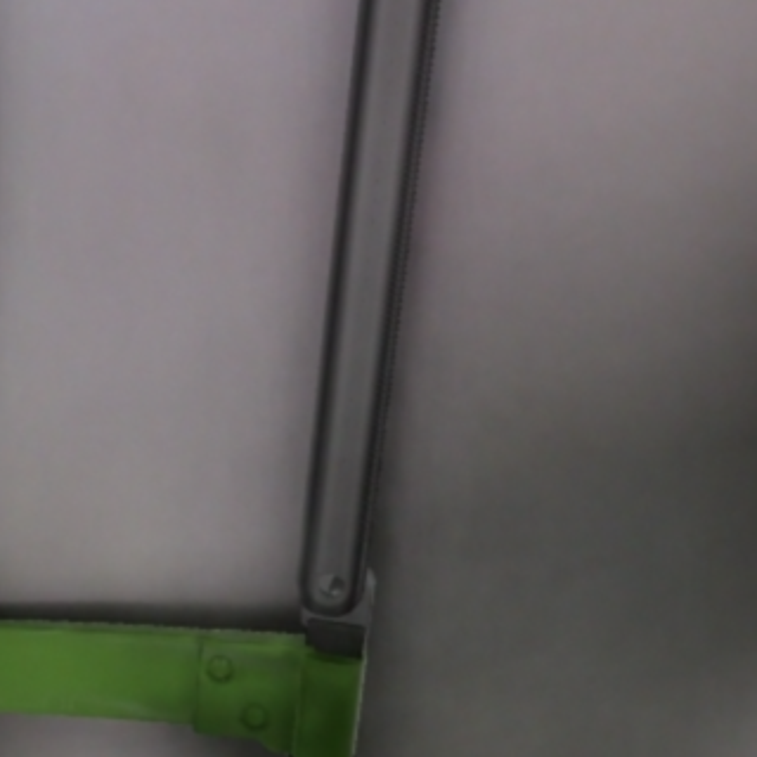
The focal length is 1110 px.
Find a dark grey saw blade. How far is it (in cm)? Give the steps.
Location: (339, 481)
Edge pixels: (328, 268), (401, 276)
Size in pixels = √((401 - 328)² + (276 - 268)²) = 73 px
True size ≈ 1.1 cm
Depth = focal length × true size / size in pixels = 1110 × 1.1 / 73 = 16.7 cm
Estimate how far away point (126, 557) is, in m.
0.20
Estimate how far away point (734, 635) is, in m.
0.20
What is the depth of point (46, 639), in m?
0.19
